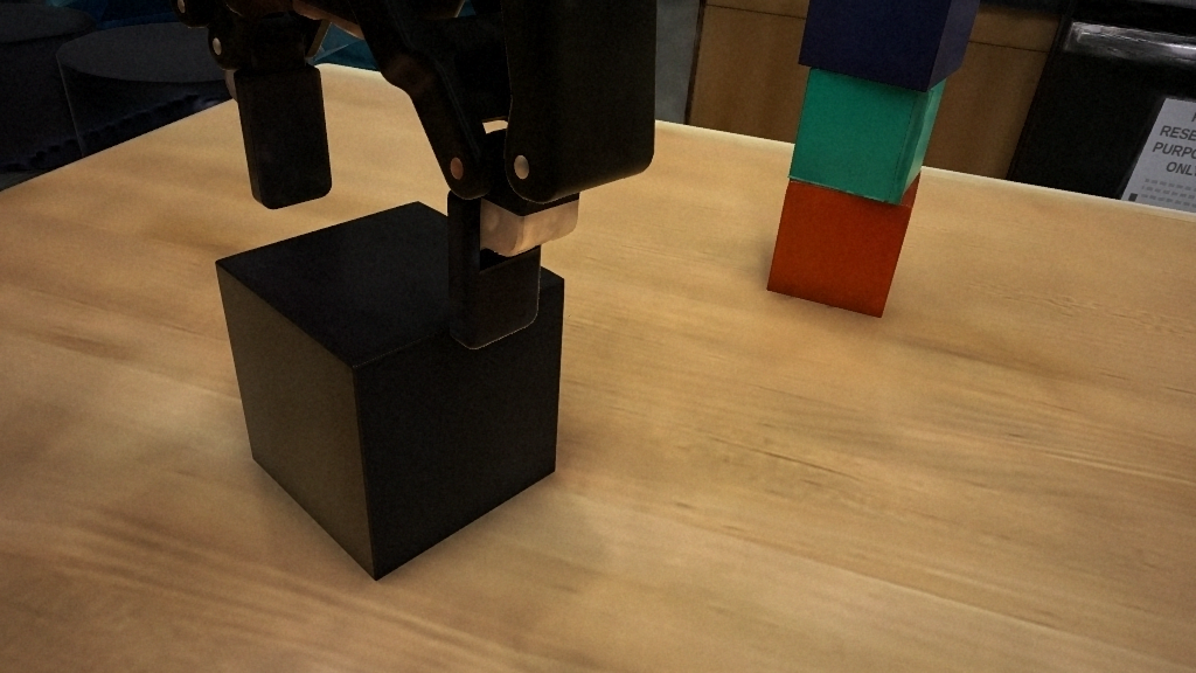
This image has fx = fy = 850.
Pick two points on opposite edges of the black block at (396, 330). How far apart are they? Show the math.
Actual size: about 9.4 cm
Edge pixels: (363, 216), (456, 532)
Apparent size = sqrt((456 - 363)^2 + (532 - 216)^2) = 329 px
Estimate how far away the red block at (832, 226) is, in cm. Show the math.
Actual size: about 5.0 cm
Edge pixels: (781, 214), (902, 244)
Apparent size = sqrt((902 - 781)^2 + (244 - 214)^2) = 125 px
Depth = focal length * actual size / apparent size = 850 * 5.0 / 125 = 34.0 cm
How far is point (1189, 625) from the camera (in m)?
0.23
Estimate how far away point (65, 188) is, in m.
0.41
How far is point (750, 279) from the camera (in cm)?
38.2
